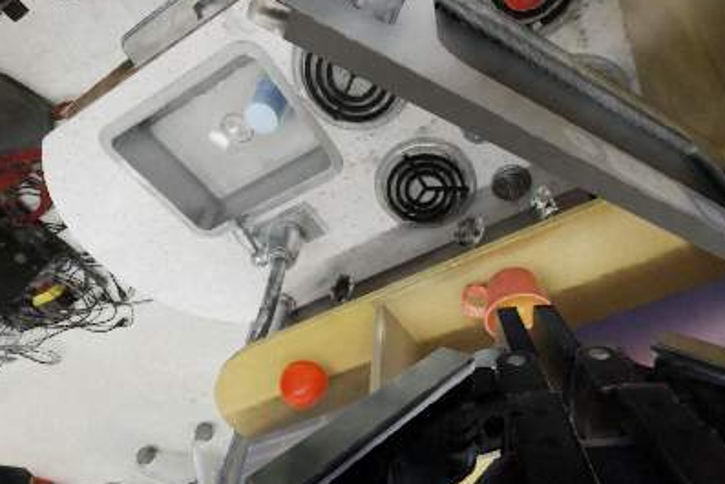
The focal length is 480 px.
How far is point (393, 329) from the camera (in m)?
0.444
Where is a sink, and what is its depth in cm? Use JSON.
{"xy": [234, 172], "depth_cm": 69.5}
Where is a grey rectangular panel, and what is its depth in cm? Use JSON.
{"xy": [649, 174], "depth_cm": 19.8}
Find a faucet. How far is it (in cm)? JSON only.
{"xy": [278, 271], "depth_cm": 60.4}
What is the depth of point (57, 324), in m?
1.627
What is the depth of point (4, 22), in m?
1.004
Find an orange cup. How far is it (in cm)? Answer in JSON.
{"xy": [503, 287], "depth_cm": 39.7}
